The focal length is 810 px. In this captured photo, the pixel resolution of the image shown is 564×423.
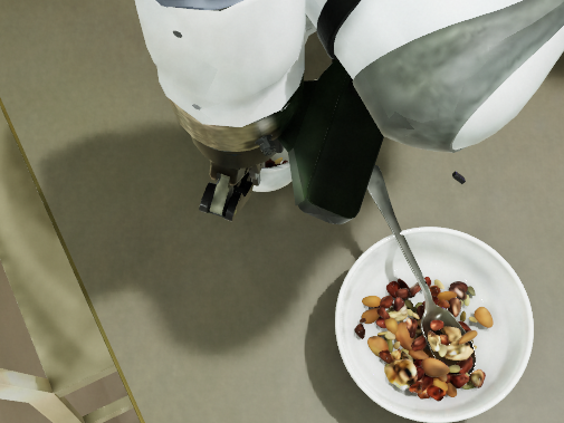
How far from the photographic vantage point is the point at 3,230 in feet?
3.530

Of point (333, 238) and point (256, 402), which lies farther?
point (333, 238)

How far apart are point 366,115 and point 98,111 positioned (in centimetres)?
37.1

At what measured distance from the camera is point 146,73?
2.698 feet

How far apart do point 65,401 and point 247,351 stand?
0.496m

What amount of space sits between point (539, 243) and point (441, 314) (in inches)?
5.29

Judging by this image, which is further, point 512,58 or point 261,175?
point 261,175

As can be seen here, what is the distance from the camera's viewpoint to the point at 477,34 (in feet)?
1.226

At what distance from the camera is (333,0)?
404mm

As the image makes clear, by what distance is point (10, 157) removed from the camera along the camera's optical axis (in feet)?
3.646

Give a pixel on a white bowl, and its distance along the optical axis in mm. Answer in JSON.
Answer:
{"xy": [507, 335], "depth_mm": 699}

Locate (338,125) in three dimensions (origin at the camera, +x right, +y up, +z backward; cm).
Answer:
(3.6, 5.5, -51.6)

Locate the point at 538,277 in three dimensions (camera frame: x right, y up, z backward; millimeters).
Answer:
(240, -62, -760)

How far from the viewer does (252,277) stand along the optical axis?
752 mm

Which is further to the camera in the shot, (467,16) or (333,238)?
(333,238)

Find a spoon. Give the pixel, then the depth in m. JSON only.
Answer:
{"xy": [432, 314], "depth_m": 0.710}

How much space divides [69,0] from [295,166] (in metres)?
0.452

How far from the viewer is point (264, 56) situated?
1.304 ft

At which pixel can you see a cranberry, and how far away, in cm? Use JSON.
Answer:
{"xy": [393, 288], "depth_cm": 72.4}

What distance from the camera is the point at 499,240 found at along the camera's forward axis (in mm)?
772
